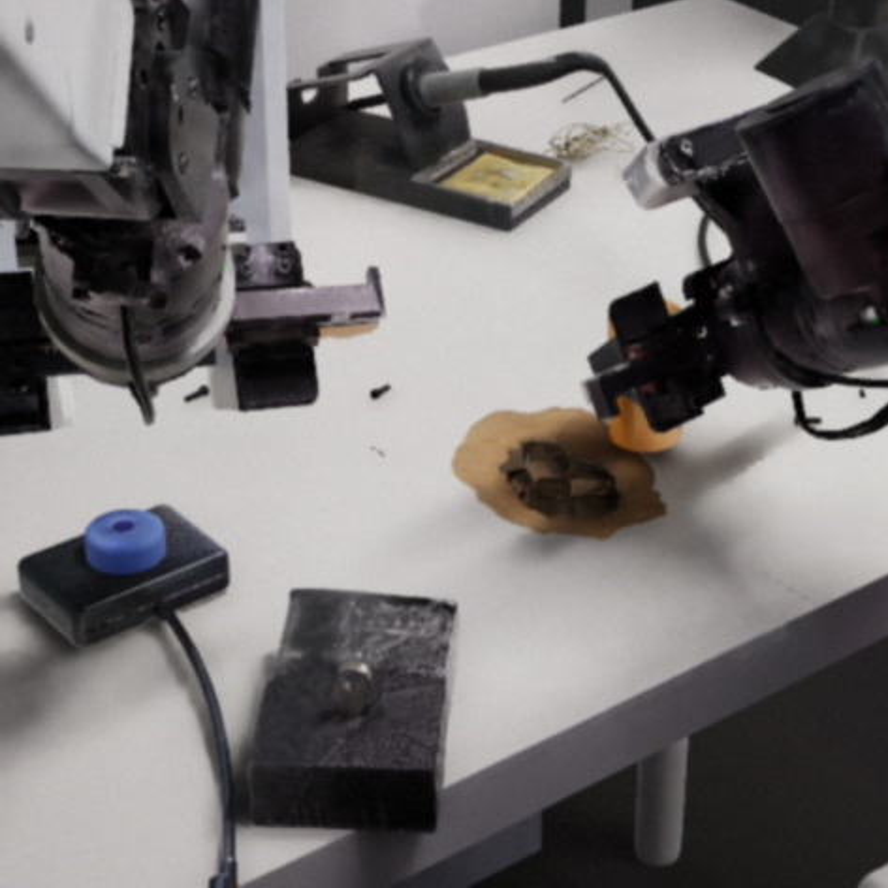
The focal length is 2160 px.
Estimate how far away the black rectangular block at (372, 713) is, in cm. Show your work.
Real size ~ 6.8 cm
Edge pixels: (260, 704), (447, 720)
Size in pixels = sqrt((447 - 260)**2 + (720 - 704)**2) = 188 px
Distance from the camera = focal length * real size / size in pixels = 2160 * 6.8 / 188 = 78.1 cm
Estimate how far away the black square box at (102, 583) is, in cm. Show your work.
Real size ~ 7.5 cm
Edge pixels: (37, 609), (215, 541)
Size in pixels = sqrt((215 - 37)**2 + (609 - 541)**2) = 191 px
Distance from the camera = focal length * real size / size in pixels = 2160 * 7.5 / 191 = 84.8 cm
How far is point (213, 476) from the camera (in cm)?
96.5
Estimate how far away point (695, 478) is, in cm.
97.7
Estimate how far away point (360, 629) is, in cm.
81.9
